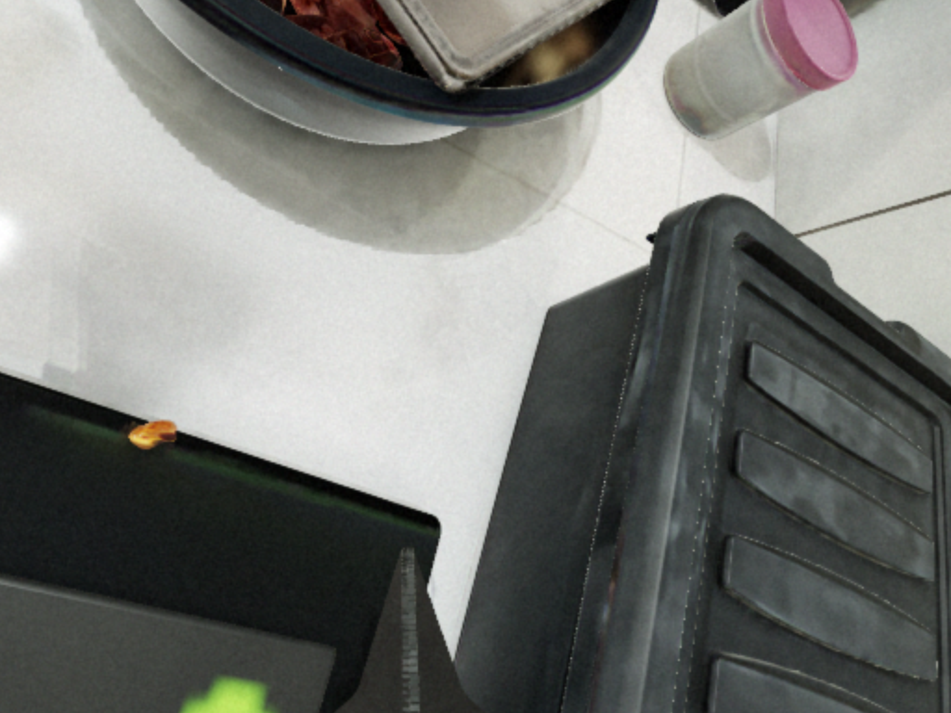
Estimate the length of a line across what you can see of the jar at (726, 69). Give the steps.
Physical size ≈ 9.4 cm
Endpoints: (706, 30), (755, 122)
Size in pixels = √((755 - 706)² + (122 - 30)²) = 104 px
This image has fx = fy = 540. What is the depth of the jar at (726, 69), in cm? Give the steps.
Distance = focal length × physical size / size in pixels = 540 × 9.4 / 104 = 48.8 cm
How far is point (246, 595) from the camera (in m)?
0.201
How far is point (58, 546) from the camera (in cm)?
18.0
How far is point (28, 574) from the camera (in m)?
0.175
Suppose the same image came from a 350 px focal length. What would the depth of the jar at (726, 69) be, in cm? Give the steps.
Distance = focal length × physical size / size in pixels = 350 × 9.4 / 104 = 31.6 cm
